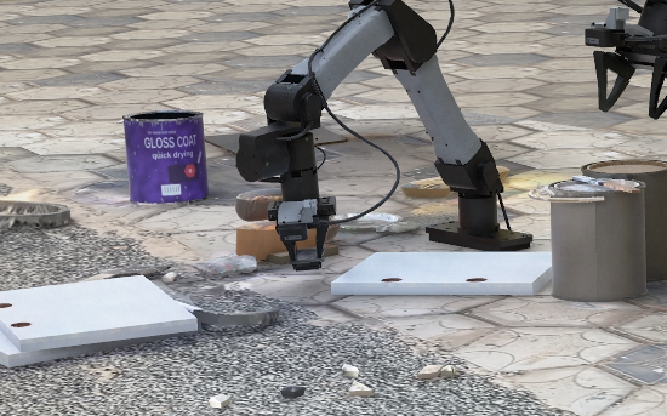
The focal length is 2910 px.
- The white panel seen at 404,268 is how far from the camera, in feet? Format: JSON
- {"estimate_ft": 14.5}
- Pixel 565,240 is how far from the camera, in feet? Format: JSON
- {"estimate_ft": 13.8}
- Pixel 665,29 is how far from the camera, in feet? Format: JSON
- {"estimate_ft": 13.0}
- The purple open paint can seen at 161,147 is how far from the camera, in feet? Format: JSON
- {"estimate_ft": 16.8}
- Pixel 296,262 is how far from the camera, in feet? Format: JSON
- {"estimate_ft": 14.4}
- Pixel 402,252 is how far from the camera, in feet? Format: JSON
- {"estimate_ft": 15.0}
